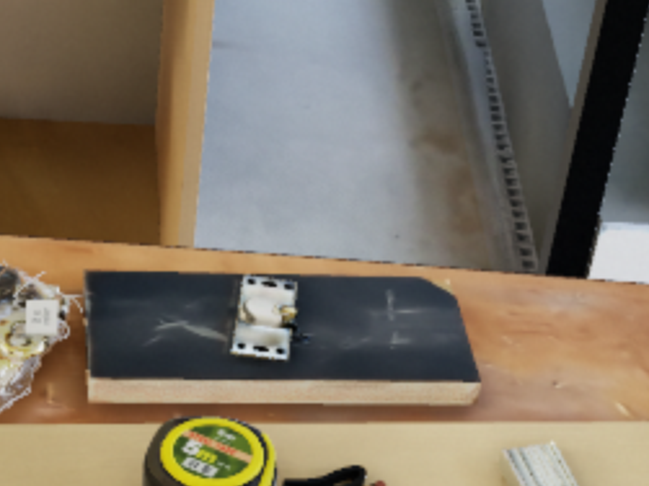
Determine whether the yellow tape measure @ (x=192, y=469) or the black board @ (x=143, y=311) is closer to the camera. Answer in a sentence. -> Of the yellow tape measure @ (x=192, y=469) and the black board @ (x=143, y=311), nearest the camera position is the yellow tape measure.
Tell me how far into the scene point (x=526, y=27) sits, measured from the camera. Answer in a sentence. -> Seen from the camera, point (x=526, y=27) lies at a depth of 107.5 inches.
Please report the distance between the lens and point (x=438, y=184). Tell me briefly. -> Point (x=438, y=184) has a depth from the camera of 105.8 inches.
